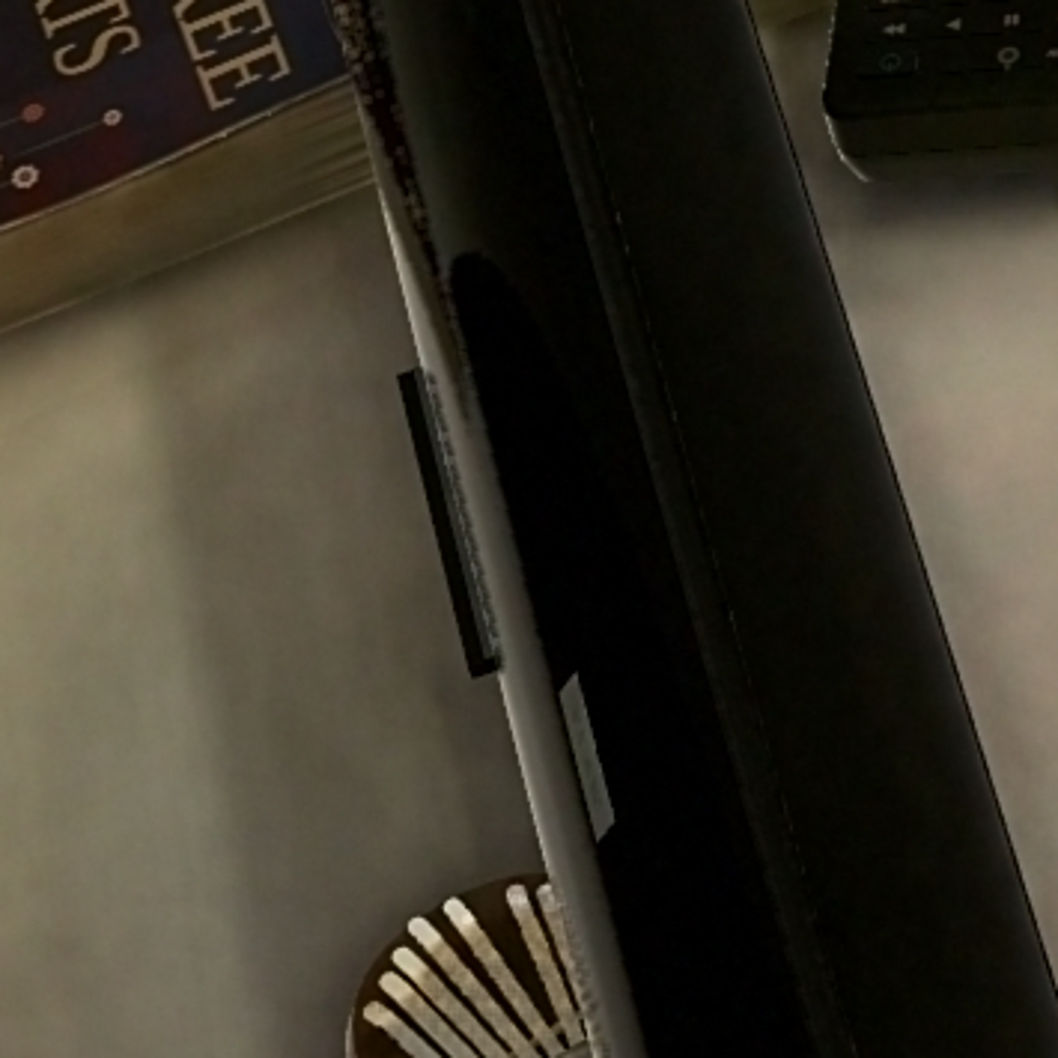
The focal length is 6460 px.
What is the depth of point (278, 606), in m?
1.093
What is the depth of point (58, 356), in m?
1.142
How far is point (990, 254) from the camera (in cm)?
111.3
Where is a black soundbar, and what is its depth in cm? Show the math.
Location: (597, 120)
Endpoints: (438, 540), (873, 404)
Size in the image = √((873 − 438)² + (540 − 404)²) = 456 px
Physical size ≈ 7.3 cm
Distance from the camera = focal length × physical size ÷ size in the image = 6460 × 7.3 ÷ 456 = 103.4 cm
